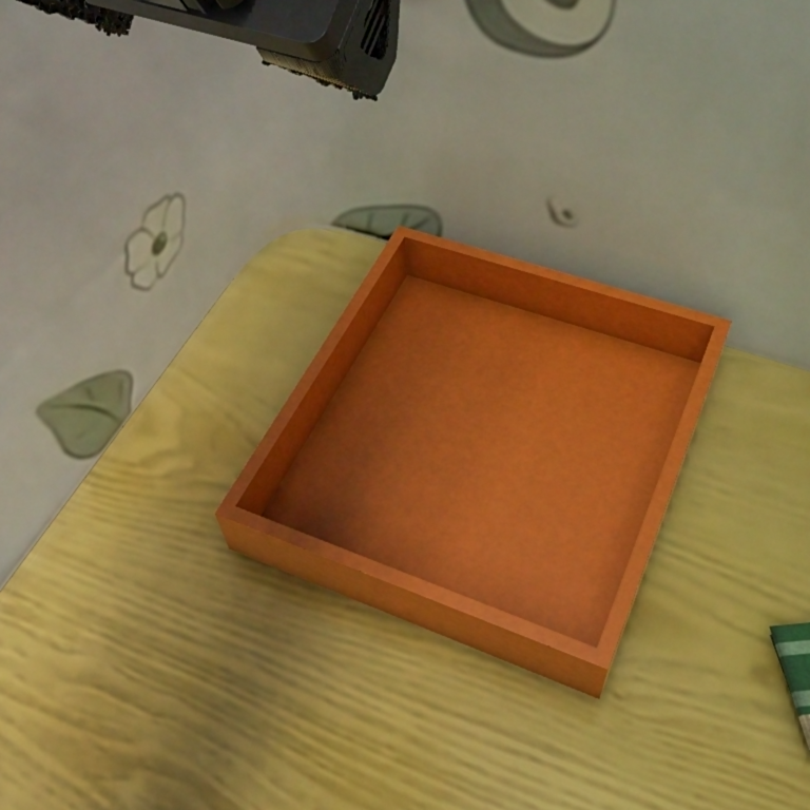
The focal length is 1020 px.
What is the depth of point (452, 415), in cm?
60.5
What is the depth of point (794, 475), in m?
0.57
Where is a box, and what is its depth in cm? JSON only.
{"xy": [554, 480], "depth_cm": 57.4}
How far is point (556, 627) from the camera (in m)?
0.52
